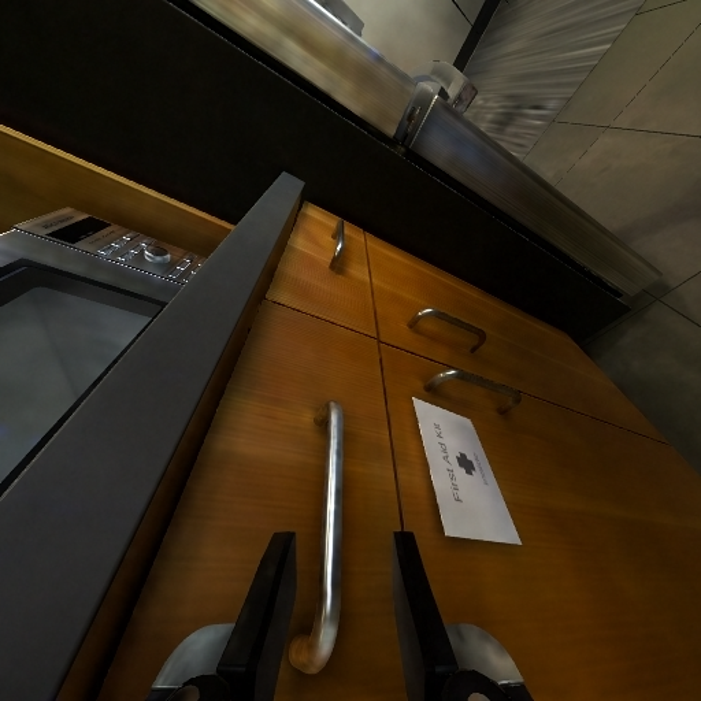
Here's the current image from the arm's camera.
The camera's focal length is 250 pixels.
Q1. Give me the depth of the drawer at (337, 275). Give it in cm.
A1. Around 30.4 cm.

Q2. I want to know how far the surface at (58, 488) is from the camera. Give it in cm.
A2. I'd say 7.9 cm.

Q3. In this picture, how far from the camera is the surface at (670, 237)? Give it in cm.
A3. About 60.4 cm.

